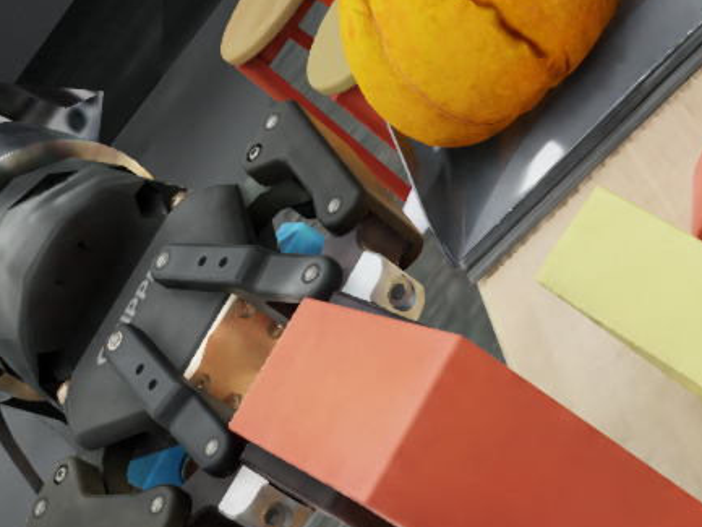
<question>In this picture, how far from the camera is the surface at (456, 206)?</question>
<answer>649 mm</answer>
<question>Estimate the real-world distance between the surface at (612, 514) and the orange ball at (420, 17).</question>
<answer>349 mm</answer>
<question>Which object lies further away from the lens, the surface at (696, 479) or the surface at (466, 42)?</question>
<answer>the surface at (466, 42)</answer>
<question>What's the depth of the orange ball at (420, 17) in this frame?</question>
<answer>573 mm</answer>
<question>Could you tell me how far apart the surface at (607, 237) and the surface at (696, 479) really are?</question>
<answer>85 mm</answer>
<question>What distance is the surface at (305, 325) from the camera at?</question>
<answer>303 mm</answer>
